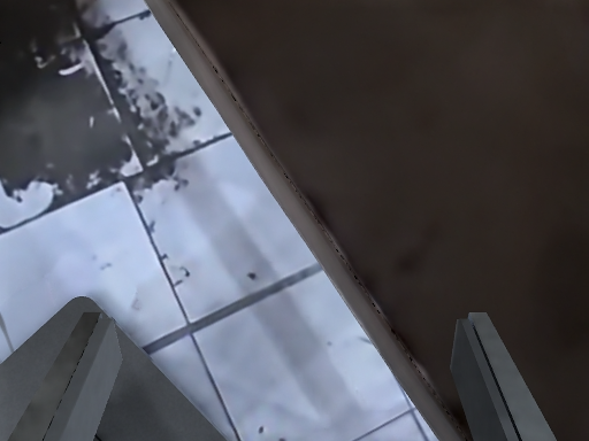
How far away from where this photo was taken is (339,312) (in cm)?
101.2

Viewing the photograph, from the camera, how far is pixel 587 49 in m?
0.248

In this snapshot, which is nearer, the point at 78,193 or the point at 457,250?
the point at 457,250

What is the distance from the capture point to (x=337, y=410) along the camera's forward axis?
977 mm

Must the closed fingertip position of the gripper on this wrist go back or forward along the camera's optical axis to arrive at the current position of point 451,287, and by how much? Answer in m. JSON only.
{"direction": "forward", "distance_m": 0.091}

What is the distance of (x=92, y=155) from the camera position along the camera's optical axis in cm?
103.0

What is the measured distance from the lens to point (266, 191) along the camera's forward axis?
1.046 metres

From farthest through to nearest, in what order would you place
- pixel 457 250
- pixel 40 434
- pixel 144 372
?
1. pixel 144 372
2. pixel 457 250
3. pixel 40 434

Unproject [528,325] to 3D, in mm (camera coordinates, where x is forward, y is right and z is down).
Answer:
(220, 96, 43)

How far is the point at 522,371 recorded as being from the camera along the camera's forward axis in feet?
0.710

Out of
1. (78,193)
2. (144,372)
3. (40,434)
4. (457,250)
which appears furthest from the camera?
(78,193)

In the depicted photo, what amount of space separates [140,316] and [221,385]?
0.193 meters

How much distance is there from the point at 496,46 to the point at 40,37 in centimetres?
105.6

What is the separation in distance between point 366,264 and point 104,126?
93.7 cm

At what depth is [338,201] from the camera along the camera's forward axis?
224 mm

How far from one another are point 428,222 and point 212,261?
817mm

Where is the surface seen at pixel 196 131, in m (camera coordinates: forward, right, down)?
(1.057, -0.193, -0.175)

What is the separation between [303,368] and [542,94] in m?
0.820

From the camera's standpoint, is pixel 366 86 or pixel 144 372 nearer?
pixel 366 86

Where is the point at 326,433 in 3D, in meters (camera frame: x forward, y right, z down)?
(0.968, 0.057, 0.384)

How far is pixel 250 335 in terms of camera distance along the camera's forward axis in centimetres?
99.0

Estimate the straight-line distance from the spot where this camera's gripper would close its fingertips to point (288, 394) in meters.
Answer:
0.893

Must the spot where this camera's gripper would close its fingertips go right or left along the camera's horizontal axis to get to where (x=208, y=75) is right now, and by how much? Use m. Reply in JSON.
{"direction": "left", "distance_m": 0.036}

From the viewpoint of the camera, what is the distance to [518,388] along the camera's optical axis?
0.107 meters

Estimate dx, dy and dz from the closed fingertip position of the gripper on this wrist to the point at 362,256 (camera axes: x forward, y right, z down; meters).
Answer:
(0.090, 0.030, -0.014)

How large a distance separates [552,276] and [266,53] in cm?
15.4

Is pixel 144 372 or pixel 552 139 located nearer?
pixel 552 139
